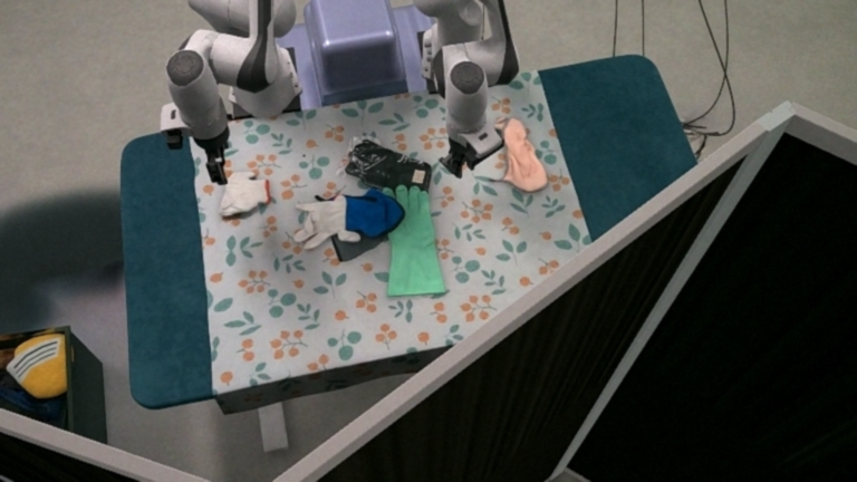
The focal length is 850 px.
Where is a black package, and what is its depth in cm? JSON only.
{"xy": [375, 171], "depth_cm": 206.2}
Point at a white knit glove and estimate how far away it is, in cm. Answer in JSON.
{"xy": [246, 198], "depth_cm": 202.1}
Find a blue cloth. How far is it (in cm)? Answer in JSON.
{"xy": [384, 219], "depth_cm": 199.9}
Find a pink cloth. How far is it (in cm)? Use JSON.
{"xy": [528, 170], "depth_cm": 207.2}
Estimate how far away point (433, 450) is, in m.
1.023
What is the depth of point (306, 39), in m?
2.727
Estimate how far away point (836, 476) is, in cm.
152.7
